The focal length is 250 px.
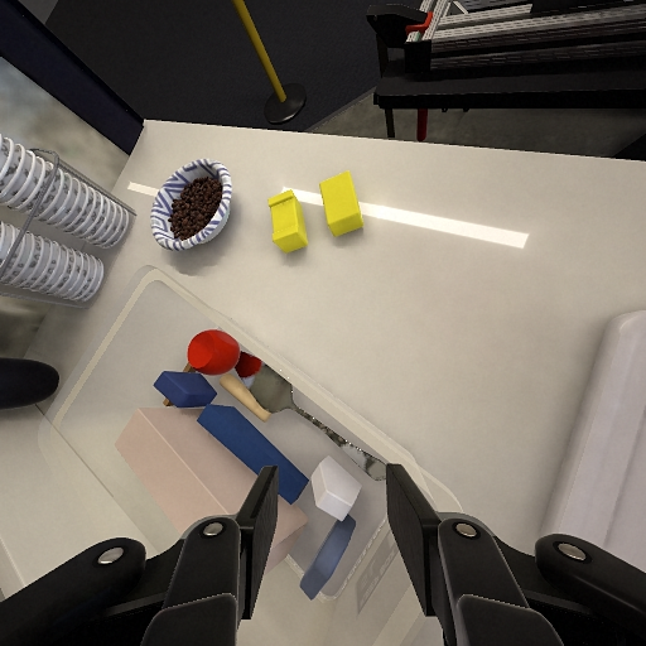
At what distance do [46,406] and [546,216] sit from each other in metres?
0.77

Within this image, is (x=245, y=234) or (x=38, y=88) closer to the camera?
(x=245, y=234)

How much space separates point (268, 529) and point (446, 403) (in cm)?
20.8

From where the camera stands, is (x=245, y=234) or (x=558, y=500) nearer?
(x=558, y=500)

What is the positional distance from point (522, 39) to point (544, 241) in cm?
35.5

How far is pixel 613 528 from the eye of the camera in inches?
7.13

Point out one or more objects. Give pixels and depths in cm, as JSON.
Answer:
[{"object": "yellow block", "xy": [340, 221], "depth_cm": 29.2}, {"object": "patterned dish", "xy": [192, 173], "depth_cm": 39.5}, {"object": "spatula", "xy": [266, 390], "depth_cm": 28.7}, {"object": "dark blue slab", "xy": [227, 419], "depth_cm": 27.7}, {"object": "slate-blue block", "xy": [340, 543], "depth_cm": 20.1}]

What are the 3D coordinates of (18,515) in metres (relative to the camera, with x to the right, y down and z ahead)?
(-0.338, 0.214, 0.279)

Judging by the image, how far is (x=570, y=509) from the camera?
0.610ft

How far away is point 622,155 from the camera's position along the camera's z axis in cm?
92.8

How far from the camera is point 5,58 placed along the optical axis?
14.21 inches

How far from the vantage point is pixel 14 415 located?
405 millimetres

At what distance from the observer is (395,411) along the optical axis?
25.2 cm

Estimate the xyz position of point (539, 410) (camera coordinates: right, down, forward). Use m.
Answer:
(0.185, 0.075, 0.215)

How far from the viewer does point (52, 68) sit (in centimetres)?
39.8

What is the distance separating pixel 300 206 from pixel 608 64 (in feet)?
1.52

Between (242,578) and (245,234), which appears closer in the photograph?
(242,578)

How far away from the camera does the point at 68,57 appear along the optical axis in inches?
16.07
